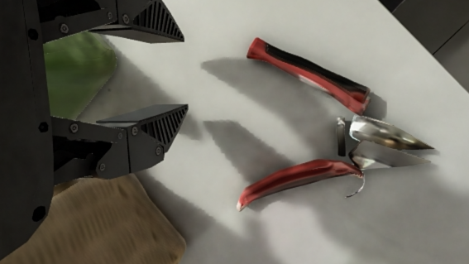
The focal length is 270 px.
distance left right from fingers to the point at (371, 165), in centimeters?
Answer:
15.8 right
What's the sideways correction so the jaws line up with the point at (361, 98), in centimeters?
Answer:
14.6 right
In the wrist cam, what up/down offset separates the end effector's pointing axis from the point at (361, 98), in centimeters?
Answer:
1.9 down
